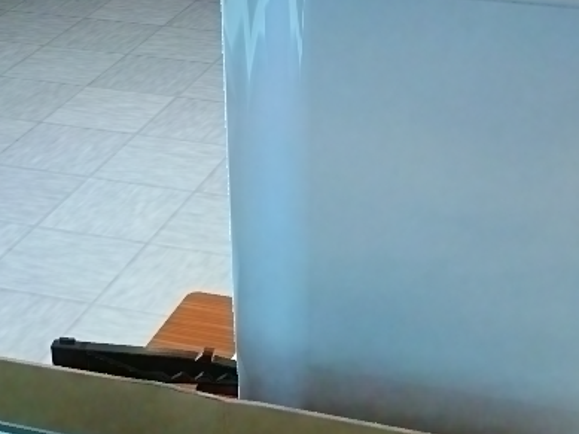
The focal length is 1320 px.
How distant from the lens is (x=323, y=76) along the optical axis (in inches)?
35.52

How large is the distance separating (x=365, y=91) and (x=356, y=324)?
18.3 centimetres

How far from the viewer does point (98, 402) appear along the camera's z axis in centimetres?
103.9

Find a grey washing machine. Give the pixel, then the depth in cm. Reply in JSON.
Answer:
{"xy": [566, 186], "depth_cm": 87.9}

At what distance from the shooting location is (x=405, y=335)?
0.966 meters

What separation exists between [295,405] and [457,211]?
0.223m

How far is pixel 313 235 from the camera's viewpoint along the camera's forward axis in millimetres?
955

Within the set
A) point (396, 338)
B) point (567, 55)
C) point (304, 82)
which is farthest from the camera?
point (396, 338)

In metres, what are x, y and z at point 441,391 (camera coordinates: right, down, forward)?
(0.113, 0.130, 0.977)

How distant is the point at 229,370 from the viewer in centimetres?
122.0

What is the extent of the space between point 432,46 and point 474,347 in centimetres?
22.5

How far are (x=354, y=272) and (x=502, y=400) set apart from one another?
0.144 m

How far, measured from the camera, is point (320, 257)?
96.1 cm

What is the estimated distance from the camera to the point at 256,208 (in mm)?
969

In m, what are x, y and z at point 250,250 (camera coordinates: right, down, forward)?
(-0.029, 0.025, 0.986)

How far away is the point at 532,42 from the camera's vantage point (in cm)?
84.8

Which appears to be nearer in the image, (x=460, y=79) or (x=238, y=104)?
(x=460, y=79)

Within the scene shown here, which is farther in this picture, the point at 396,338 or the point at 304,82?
the point at 396,338
